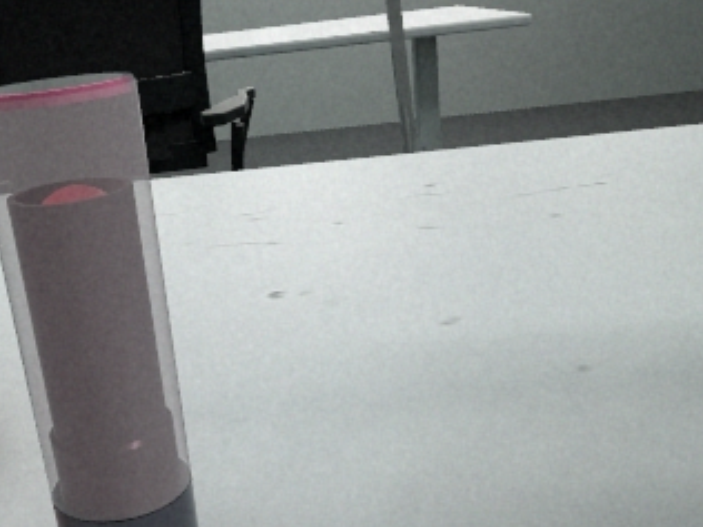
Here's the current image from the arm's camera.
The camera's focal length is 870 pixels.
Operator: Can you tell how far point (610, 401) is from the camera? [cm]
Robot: around 20.9 centimetres
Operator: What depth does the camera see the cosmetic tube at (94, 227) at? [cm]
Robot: around 9.4 centimetres
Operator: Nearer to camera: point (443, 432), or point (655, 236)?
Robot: point (443, 432)
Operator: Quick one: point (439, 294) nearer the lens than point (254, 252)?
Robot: yep
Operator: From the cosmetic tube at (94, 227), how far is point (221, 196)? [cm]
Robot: around 35.3 centimetres
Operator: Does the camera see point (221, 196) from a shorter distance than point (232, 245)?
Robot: nope
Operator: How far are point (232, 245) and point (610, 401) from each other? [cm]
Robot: around 18.6 centimetres
